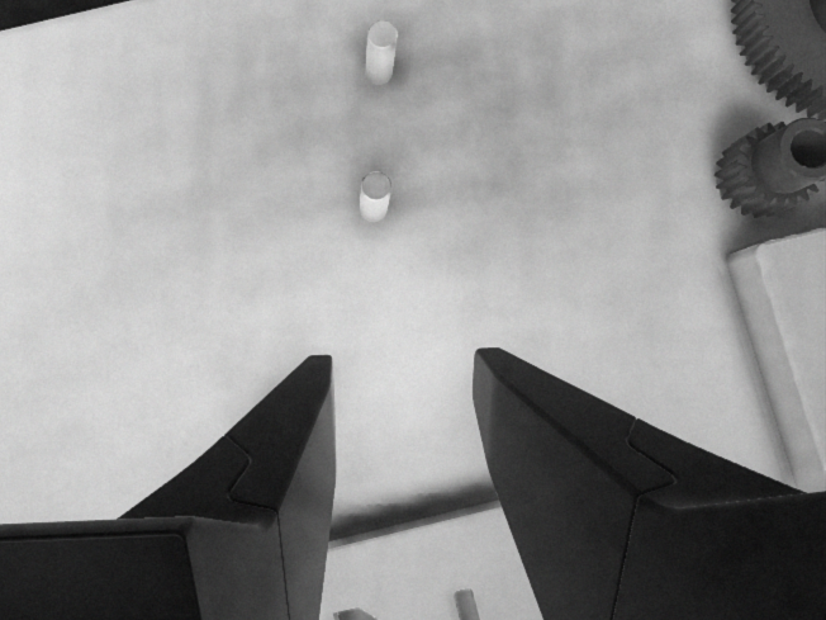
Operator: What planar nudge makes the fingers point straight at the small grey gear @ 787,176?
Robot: Right by 9.8 centimeters; up by 2.4 centimeters
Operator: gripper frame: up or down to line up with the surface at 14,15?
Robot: Up
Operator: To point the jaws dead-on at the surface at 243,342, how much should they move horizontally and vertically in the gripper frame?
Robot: Left by 3.7 centimeters; down by 2.0 centimeters
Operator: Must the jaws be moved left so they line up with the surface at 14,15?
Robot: Yes
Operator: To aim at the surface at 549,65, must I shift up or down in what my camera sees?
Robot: Up
